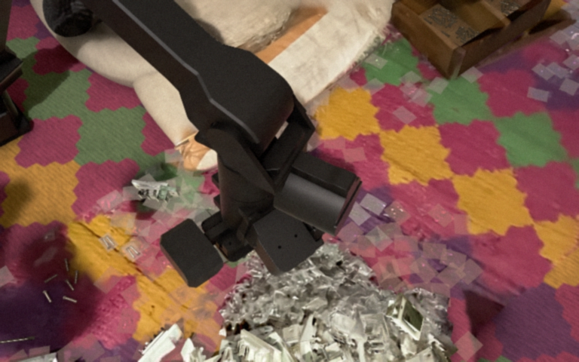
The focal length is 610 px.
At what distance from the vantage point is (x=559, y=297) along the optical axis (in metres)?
0.692

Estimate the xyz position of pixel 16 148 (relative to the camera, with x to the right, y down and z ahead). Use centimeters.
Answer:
(-35.1, -4.1, 78.7)

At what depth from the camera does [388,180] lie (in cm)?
77.6

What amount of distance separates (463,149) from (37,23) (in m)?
0.649

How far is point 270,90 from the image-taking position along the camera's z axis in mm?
484

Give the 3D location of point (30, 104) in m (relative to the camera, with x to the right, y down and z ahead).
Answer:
(-0.352, -0.104, 0.829)

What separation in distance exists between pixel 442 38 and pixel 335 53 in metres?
0.149

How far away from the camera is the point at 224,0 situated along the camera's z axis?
0.881 metres

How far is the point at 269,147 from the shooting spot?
541 millimetres

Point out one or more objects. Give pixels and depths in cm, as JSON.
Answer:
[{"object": "white plastic fitting", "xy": [162, 344], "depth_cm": 62.9}, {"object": "wooden box", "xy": [448, 62], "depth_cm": 85.9}]

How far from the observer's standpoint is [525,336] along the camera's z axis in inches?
26.20

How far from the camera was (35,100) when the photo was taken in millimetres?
833

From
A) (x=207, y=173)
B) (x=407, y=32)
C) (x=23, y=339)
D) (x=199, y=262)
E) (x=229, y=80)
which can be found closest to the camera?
(x=229, y=80)

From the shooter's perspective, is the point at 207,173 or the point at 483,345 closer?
the point at 483,345

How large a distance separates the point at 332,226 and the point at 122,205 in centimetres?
32.9

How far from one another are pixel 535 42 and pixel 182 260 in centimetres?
64.8

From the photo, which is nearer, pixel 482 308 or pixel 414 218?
pixel 482 308

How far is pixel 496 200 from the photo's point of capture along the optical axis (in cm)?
76.4
